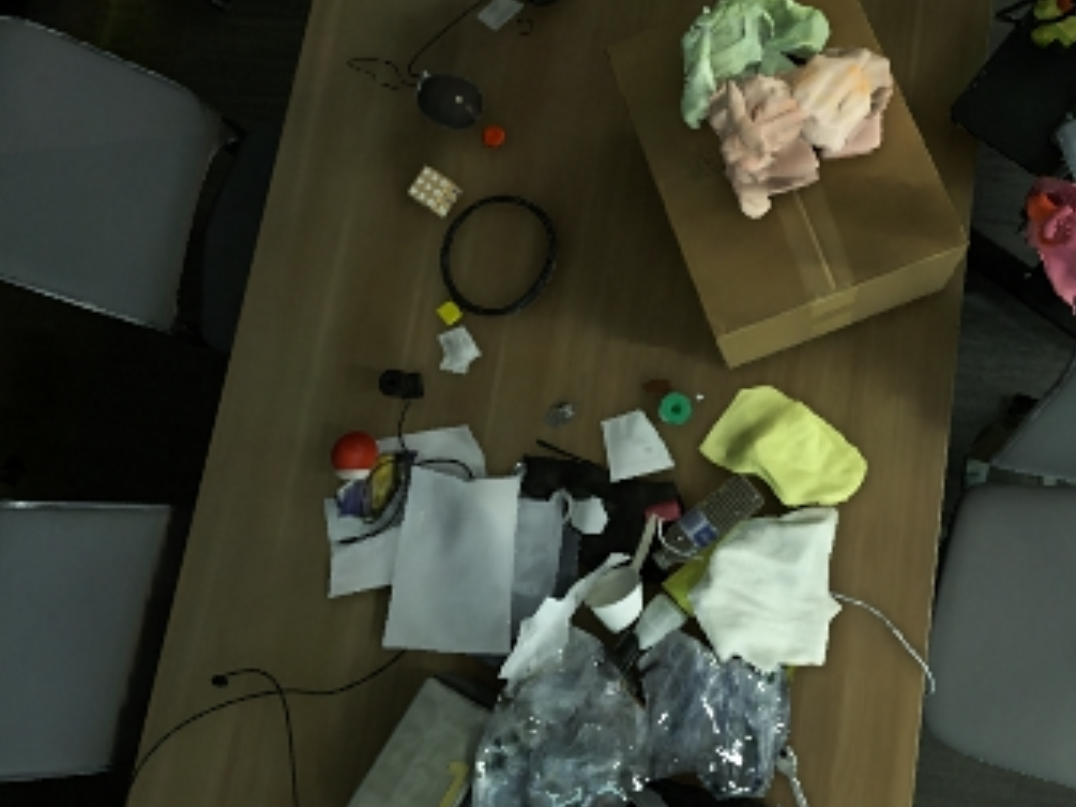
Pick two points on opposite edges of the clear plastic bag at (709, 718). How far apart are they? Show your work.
True size ≈ 21.3 cm
Endpoints: (646, 700), (786, 740)
Size in pixels = √((786 − 646)² + (740 − 700)²) = 146 px
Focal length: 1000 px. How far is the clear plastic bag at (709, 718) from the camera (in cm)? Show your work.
Depth = focal length × true size / size in pixels = 1000 × 21.3 / 146 = 145.9 cm
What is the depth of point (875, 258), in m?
1.303
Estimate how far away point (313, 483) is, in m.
1.667
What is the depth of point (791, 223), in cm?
133.4
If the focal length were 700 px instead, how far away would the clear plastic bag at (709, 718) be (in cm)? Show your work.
Depth = focal length × true size / size in pixels = 700 × 21.3 / 146 = 102.1 cm
